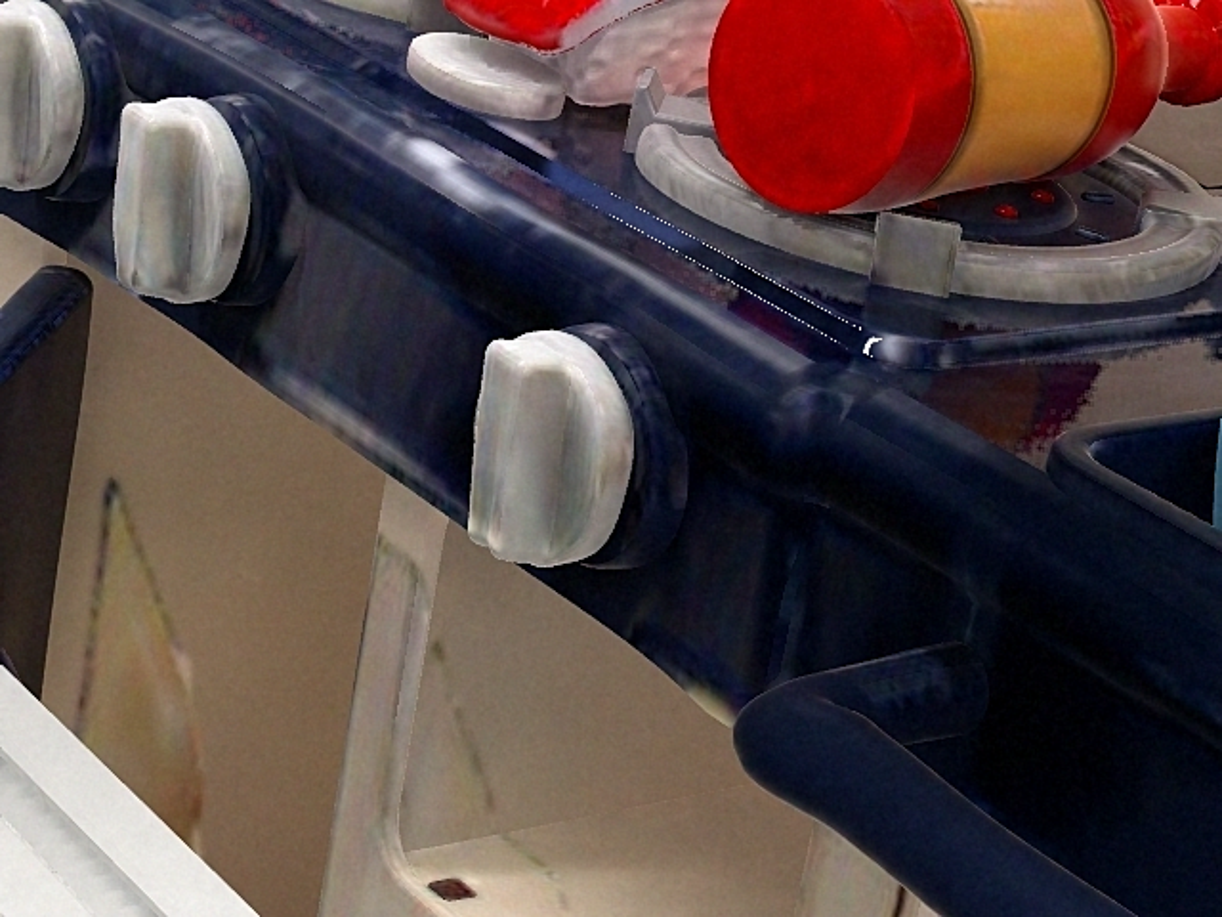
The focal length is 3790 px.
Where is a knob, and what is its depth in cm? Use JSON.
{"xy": [548, 383], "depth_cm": 45.6}
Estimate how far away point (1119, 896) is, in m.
0.415
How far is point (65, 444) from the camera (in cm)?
58.6
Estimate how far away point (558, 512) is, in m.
0.464
